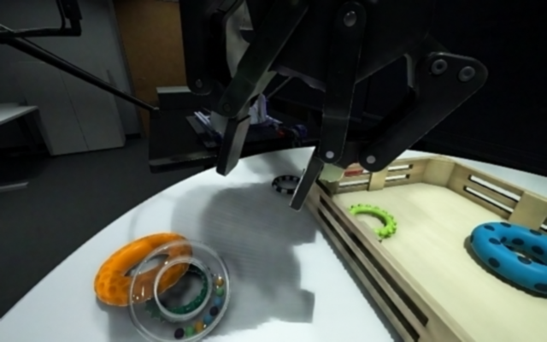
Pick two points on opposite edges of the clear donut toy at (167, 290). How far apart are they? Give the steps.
Real span ≈ 8.0 cm
Edges: (128, 290), (230, 290)
Span in pixels = 230 - 128 = 102 px
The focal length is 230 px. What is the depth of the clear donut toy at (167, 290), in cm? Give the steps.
Distance = focal length * real span / span in pixels = 230 * 8.0 / 102 = 18.0 cm
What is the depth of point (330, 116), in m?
0.108
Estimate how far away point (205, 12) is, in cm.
10.9
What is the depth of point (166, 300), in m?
0.218
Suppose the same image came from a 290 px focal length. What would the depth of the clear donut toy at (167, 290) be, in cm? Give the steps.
Distance = focal length * real span / span in pixels = 290 * 8.0 / 102 = 22.7 cm
